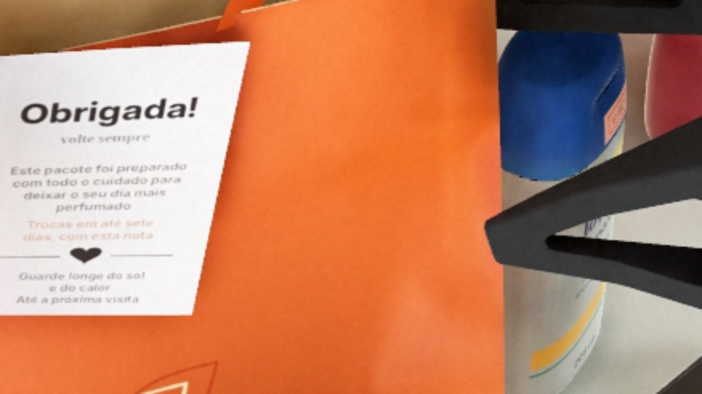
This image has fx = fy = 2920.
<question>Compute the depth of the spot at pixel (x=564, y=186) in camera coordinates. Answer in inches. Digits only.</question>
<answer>29.4</answer>
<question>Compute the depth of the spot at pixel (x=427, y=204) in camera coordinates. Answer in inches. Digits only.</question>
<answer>31.1</answer>
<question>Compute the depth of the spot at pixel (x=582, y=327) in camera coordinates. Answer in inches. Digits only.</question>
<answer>36.8</answer>
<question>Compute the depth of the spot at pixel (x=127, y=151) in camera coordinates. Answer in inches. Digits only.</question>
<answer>29.3</answer>
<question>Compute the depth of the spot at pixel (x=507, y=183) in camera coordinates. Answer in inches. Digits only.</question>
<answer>34.4</answer>
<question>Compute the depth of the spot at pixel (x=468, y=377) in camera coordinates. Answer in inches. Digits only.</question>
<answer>32.6</answer>
